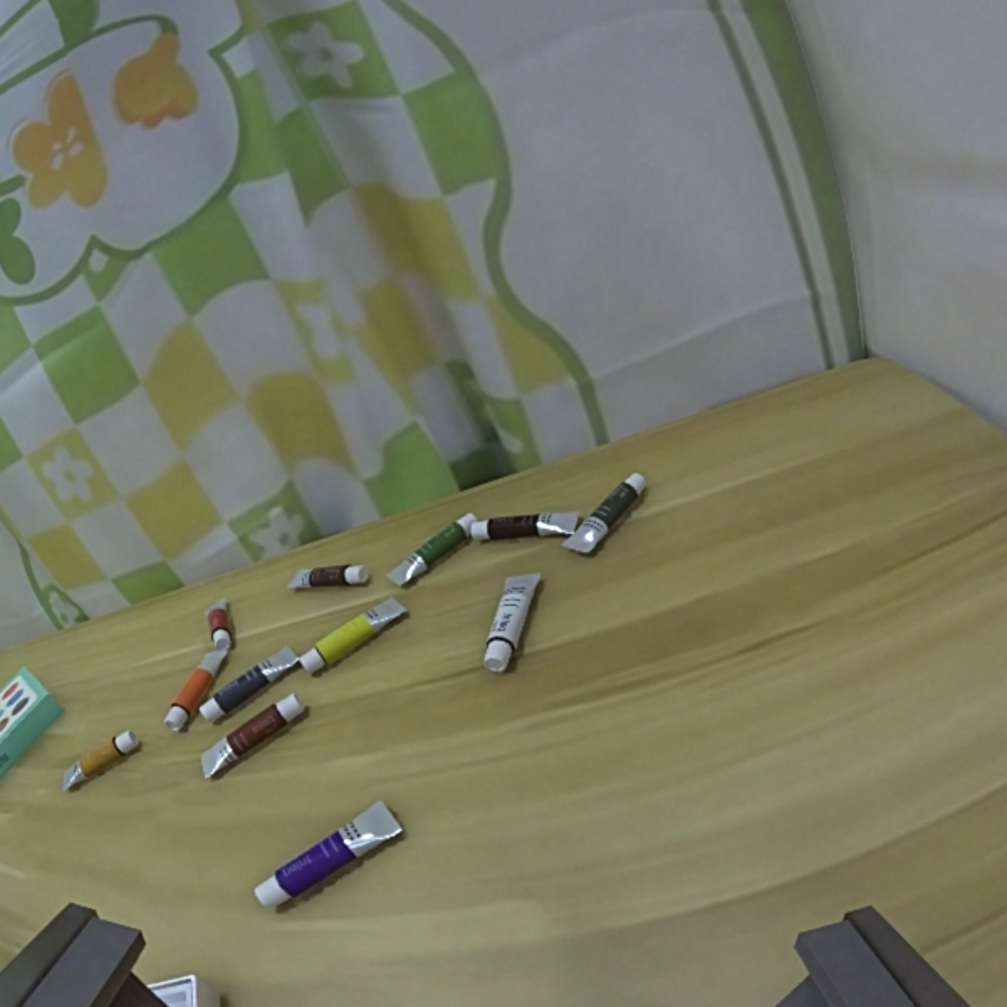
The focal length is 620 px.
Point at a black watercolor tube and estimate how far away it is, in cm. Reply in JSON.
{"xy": [551, 524], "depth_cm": 34.5}
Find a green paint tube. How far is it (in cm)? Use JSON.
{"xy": [455, 536], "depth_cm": 37.1}
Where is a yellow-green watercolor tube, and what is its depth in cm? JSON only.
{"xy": [363, 628], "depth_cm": 32.6}
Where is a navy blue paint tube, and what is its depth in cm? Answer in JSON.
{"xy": [244, 685], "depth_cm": 31.6}
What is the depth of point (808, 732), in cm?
18.7
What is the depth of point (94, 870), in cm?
23.7
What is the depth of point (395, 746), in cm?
25.7
